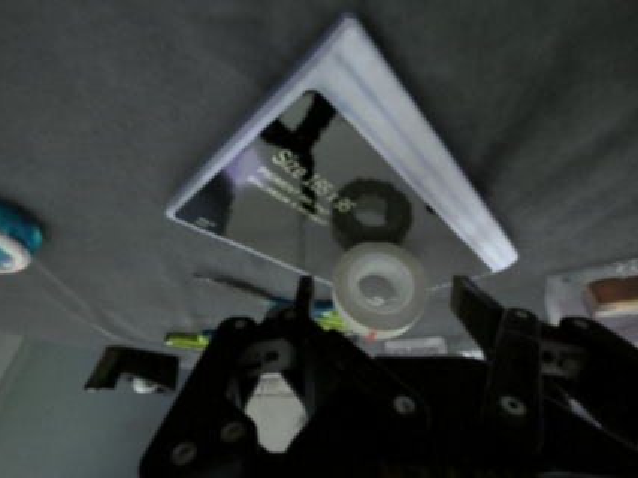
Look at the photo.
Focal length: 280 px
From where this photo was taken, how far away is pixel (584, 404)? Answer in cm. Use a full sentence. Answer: Pixel (584, 404) is at a depth of 9.6 centimeters.
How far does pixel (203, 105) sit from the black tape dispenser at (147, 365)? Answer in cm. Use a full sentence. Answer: The vector from the black tape dispenser at (147, 365) to pixel (203, 105) has a length of 55.4 centimeters.
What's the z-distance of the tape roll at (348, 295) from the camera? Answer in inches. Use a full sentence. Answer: The distance from the camera to the tape roll at (348, 295) is 5.8 inches.
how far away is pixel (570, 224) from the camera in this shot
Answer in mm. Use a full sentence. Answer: From the viewpoint of this photo, pixel (570, 224) is 179 millimeters away.
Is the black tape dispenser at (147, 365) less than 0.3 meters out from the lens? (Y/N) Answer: N
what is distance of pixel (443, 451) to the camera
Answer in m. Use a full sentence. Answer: From where the picture was taken, pixel (443, 451) is about 0.061 meters away.
